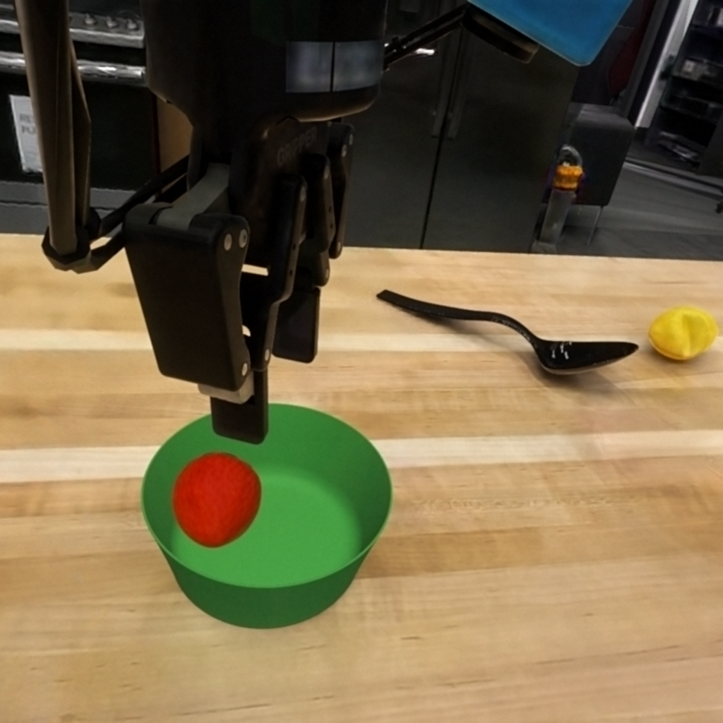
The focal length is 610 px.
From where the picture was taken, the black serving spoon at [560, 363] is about 19.8 inches away.
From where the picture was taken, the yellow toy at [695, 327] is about 20.3 inches away.
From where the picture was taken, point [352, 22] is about 6.6 inches away.
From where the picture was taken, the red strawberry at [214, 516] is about 11.3 inches away.
